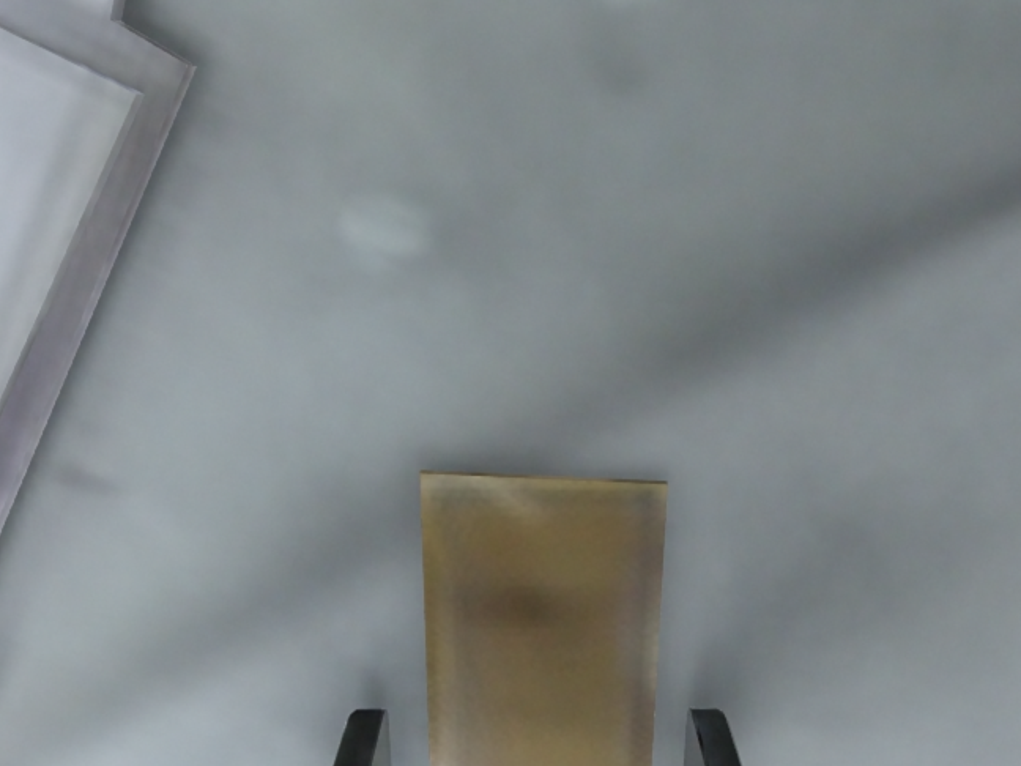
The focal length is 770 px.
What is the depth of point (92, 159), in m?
0.10
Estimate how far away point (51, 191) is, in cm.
10.5
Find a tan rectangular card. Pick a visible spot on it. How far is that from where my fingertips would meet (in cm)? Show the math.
Where the fingertips would meet: at (537, 736), depth ~ 13.7 cm
Tan rectangular card: at (542, 653), depth ~ 13.1 cm
Ahead = object depth - fingertip depth = 13.1 - 13.7 = -0.6 cm
Right of the fingertips ~ 0.1 cm
Down from the fingertips ~ -1.8 cm
Straight-line distance = sqrt(ahead**2 + right**2 + down**2) = sqrt((-0.6)**2 + 0.1**2 + (-1.8)**2) = 1.9 cm
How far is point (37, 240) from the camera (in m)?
0.11
